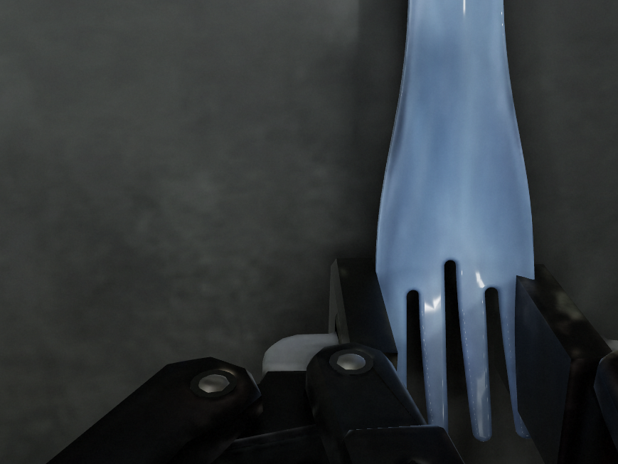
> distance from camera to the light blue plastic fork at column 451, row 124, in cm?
Approximately 15.4 cm.
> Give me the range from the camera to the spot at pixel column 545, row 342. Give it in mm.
About 143 mm from the camera.
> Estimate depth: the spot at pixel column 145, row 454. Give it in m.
I'd estimate 0.100 m.
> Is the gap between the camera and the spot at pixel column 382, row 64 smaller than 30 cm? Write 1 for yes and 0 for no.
1
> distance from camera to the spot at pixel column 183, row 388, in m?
I'd say 0.114 m.
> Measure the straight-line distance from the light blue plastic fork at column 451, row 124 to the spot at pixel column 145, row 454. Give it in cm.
The distance is about 8.1 cm.
